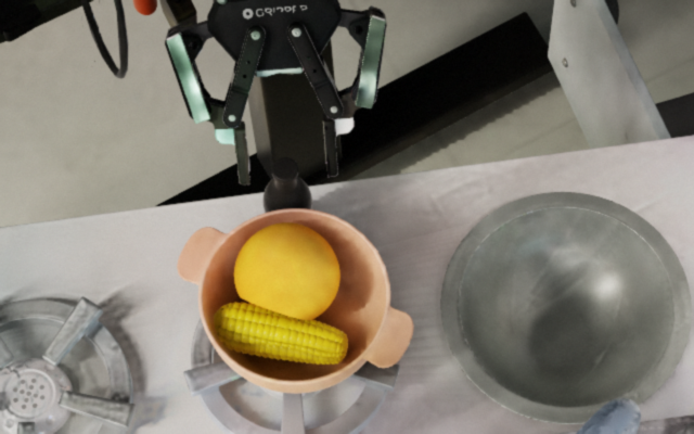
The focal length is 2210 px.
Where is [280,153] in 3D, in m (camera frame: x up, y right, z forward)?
(0.066, -0.069, 2.293)

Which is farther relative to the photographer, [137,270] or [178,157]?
[178,157]

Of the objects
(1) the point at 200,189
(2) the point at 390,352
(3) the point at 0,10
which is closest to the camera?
(2) the point at 390,352

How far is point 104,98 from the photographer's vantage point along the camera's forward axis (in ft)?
8.308

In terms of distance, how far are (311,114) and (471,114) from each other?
0.799 feet

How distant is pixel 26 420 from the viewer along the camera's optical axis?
4.649 ft

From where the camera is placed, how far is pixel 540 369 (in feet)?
4.907

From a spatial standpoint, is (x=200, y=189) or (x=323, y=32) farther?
(x=200, y=189)

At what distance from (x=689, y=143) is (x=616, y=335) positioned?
14.0cm

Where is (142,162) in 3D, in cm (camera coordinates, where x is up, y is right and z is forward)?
(6.2, -23.1, 249.6)

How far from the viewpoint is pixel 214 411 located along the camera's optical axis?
1418 millimetres

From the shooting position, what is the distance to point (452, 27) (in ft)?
8.394

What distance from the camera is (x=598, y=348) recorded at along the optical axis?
1.502m

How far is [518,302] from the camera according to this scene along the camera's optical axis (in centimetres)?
151.3

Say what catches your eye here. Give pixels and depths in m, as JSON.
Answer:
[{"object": "toy stove", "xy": [30, 387], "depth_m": 1.426}, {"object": "corn cob", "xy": [286, 339], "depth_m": 1.382}, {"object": "round fruit", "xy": [277, 273], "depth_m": 1.367}, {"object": "sink basin", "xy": [540, 345], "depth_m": 1.505}]

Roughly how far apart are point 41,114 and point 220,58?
21.5 centimetres

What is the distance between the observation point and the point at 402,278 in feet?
4.816

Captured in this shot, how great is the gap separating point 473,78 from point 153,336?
1.030 meters
